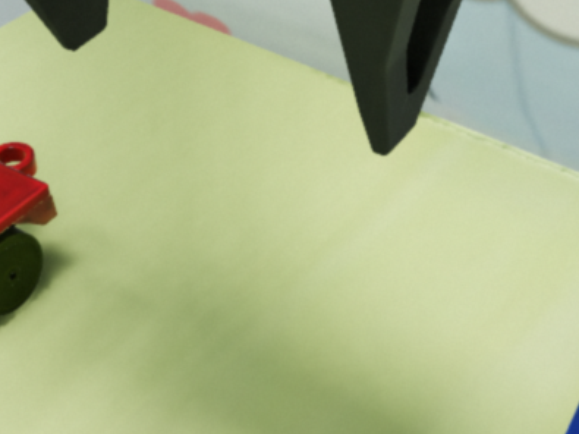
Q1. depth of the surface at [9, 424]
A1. approximately 402 mm

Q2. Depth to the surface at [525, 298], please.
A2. approximately 441 mm

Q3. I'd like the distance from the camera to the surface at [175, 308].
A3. approximately 444 mm

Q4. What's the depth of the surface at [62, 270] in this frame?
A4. approximately 464 mm

